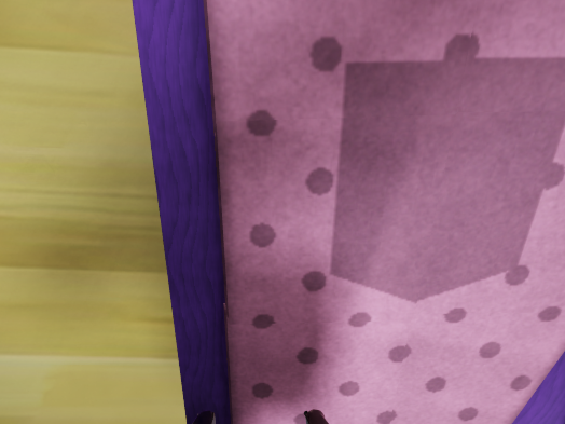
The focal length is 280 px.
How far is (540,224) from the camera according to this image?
10.0 centimetres

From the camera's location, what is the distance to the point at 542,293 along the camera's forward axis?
11.1 cm

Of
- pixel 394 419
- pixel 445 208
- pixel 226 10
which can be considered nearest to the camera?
pixel 226 10

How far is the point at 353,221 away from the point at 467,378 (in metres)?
0.089

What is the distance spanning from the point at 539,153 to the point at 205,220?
106mm

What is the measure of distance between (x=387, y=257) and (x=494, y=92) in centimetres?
5.7

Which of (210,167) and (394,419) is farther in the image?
(394,419)

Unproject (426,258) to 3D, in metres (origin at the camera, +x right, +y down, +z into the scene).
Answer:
(0.048, 0.016, 0.102)

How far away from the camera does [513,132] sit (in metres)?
0.088

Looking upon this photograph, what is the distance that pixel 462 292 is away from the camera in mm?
108

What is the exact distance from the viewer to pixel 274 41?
7.3cm

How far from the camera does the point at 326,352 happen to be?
0.372 feet

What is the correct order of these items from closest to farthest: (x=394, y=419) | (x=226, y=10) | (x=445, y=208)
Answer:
(x=226, y=10), (x=445, y=208), (x=394, y=419)

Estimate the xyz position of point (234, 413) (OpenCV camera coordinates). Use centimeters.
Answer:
(-2.2, 8.5, 12.2)

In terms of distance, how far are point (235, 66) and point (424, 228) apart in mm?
77

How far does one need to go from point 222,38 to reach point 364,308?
0.099 m

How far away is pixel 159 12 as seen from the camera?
0.072 meters

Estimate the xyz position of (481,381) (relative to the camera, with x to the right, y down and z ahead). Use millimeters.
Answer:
(81, 70, 125)

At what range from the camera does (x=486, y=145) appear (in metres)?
0.089

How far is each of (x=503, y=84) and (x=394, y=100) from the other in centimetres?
3.0

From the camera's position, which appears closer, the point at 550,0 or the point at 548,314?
the point at 550,0

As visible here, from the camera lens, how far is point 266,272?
98mm

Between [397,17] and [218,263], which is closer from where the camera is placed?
[397,17]
